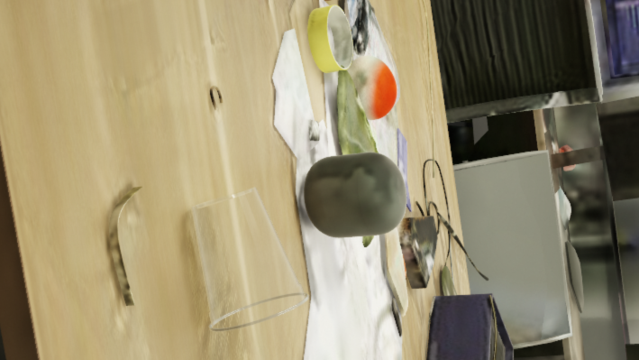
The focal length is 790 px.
[INFO] viewer distance to the white sheet @ column 285, row 81: 0.889m
[INFO] camera proximity the clear cup @ column 260, row 258 vs the yellow tape roll @ column 343, row 34: the clear cup
[INFO] measured distance the surface at column 389, row 93 to the yellow tape roll @ column 343, row 34: 0.098m
[INFO] camera distance the surface at column 389, row 93 minus the surface at column 160, row 69: 0.371m
[INFO] lens-to-surface at column 93, row 221 distance: 0.563m
[INFO] extra depth of the surface at column 408, row 117 over the surface at column 358, row 237: 0.301m
[INFO] the surface at column 492, row 308 depth from viewpoint: 1.310m
